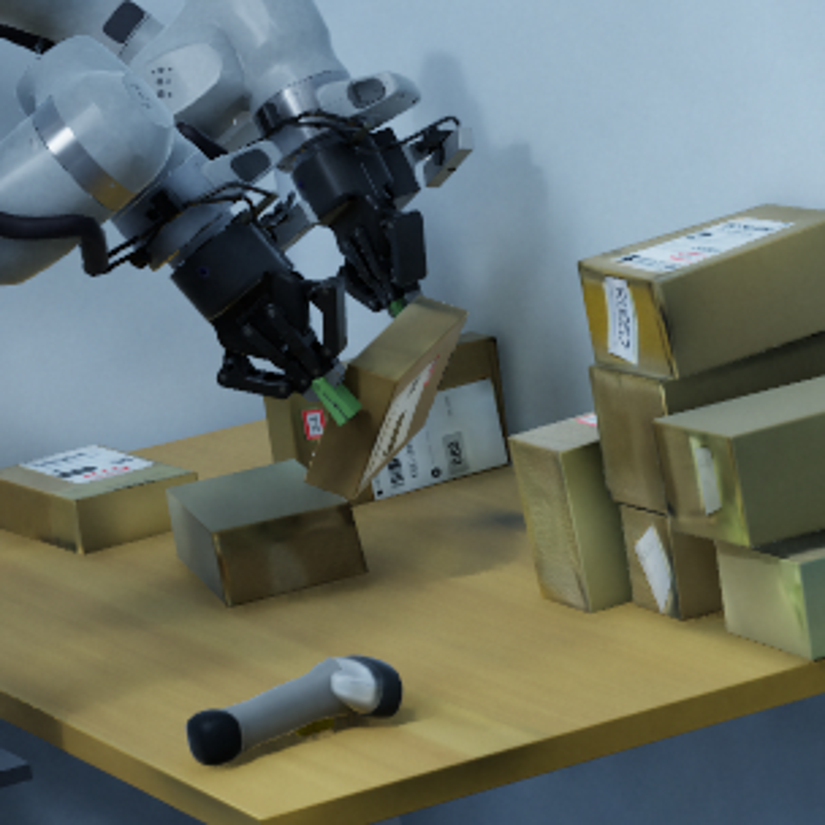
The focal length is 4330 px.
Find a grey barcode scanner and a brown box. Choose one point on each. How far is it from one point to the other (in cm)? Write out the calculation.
Grey barcode scanner: at (332, 693), depth ≈ 306.4 cm
Brown box: at (394, 359), depth ≈ 336.5 cm
Offset across the image ≈ 24.5 cm
Depth offset = 336.5 − 306.4 = 30.1 cm
Straight-line distance = √(offset across the image² + depth offset²) = √(24.5² + 30.1²) = 38.8 cm
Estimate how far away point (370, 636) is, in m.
3.320
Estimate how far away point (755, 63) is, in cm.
329.7
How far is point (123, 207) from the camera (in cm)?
327.8
